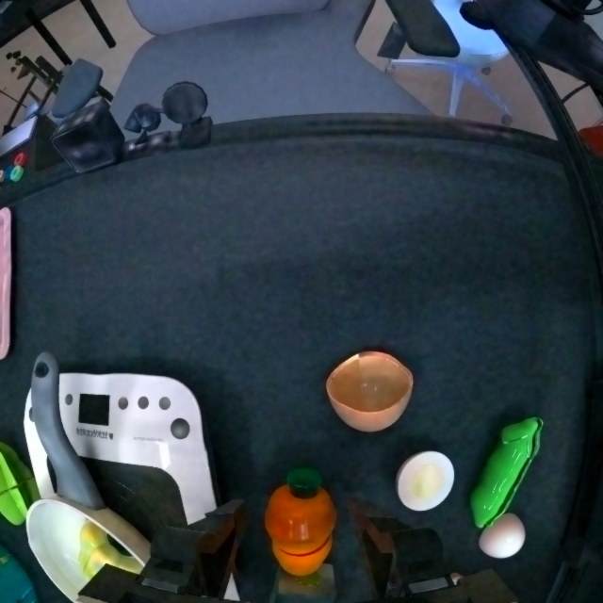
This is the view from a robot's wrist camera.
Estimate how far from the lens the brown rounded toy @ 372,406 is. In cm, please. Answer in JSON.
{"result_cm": 18}
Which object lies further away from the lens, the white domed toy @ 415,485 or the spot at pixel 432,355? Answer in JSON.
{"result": "spot at pixel 432,355"}
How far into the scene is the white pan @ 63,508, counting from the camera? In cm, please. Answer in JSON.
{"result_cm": 13}
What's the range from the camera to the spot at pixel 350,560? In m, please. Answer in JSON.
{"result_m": 0.17}
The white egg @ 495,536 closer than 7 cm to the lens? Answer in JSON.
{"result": false}
